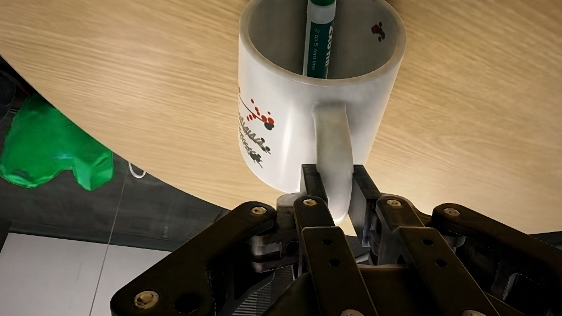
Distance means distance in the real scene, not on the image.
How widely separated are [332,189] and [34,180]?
1.491 metres

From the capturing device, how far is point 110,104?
0.317 metres

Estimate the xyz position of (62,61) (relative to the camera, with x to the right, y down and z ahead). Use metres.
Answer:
(-0.168, -0.075, 0.272)

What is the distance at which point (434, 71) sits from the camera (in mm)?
275

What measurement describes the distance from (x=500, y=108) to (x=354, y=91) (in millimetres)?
219

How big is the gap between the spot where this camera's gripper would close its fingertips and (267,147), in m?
0.053

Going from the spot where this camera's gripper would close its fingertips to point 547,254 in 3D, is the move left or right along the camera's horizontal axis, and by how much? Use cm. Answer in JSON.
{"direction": "right", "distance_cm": 5.1}

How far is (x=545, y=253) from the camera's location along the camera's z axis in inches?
3.94

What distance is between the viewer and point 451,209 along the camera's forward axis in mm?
121

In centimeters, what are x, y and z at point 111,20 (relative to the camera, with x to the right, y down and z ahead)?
(-11.4, -9.3, 23.8)

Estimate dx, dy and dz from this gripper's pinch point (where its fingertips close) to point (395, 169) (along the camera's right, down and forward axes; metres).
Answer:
(0.111, 0.002, 0.244)

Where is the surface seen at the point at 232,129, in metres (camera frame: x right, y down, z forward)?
(-0.047, -0.028, 0.348)

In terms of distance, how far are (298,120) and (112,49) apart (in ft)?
0.547

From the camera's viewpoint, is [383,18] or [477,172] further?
[477,172]

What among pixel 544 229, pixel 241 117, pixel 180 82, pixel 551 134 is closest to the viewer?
pixel 241 117

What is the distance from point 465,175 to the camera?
0.425m

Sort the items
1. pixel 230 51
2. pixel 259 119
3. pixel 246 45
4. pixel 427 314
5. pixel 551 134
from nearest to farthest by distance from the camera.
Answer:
pixel 427 314
pixel 246 45
pixel 259 119
pixel 230 51
pixel 551 134

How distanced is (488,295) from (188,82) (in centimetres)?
25.8

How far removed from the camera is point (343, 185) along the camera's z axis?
156mm

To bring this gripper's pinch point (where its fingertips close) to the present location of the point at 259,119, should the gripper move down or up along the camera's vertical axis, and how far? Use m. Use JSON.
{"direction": "up", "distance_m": 0.034}

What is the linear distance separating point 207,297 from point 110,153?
1507mm

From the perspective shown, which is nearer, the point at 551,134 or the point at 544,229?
the point at 551,134

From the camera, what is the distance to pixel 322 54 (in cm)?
23.1

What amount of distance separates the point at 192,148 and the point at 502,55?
29.3 centimetres

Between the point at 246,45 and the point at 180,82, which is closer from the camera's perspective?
the point at 246,45

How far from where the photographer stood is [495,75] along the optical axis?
0.278m

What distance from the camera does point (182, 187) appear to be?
1.532ft
